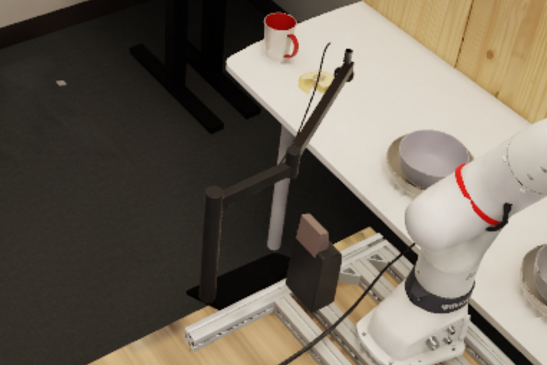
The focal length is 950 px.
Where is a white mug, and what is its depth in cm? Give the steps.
Location: (280, 38)
Endpoints: (281, 13), (281, 59)
Size in pixels = 59 − 13 = 46 px
Real size ≈ 12.8 cm
Depth = focal length × real size / size in pixels = 950 × 12.8 / 46 = 264.3 cm
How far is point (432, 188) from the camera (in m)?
1.612
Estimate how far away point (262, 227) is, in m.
3.178
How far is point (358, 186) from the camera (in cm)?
229.7
